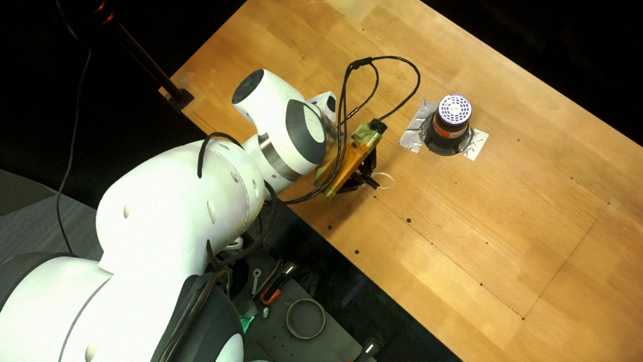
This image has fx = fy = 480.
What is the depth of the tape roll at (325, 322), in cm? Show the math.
True span ≈ 8.5 cm
Opposite edges: (286, 321), (326, 315)
Span in the image = √((326 − 286)² + (321 − 315)²) = 40 px
Depth = focal length × true span ÷ span in the image = 480 × 8.5 ÷ 40 = 102.0 cm
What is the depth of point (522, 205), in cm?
103.4
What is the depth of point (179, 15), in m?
1.17
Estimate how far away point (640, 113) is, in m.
1.34
